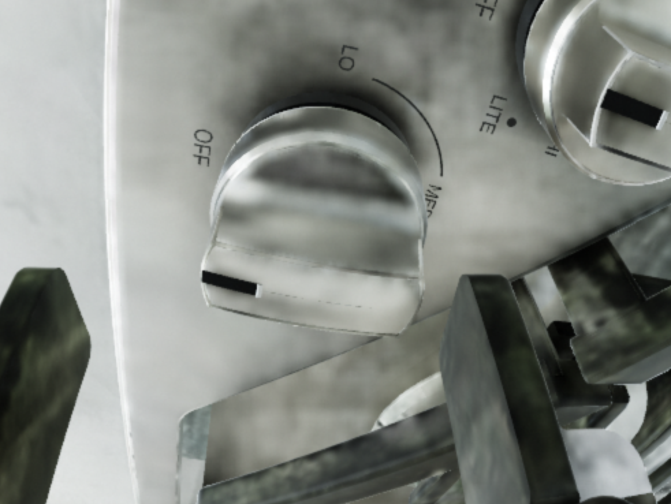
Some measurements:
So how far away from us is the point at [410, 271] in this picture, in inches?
3.5 in
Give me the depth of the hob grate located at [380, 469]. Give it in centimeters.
14.5 cm
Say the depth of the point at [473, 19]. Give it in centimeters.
9.6 cm
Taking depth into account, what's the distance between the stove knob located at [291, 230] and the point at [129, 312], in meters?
0.085 m
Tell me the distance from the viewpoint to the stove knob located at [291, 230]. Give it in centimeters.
9.0 cm
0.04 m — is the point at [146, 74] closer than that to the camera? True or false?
False
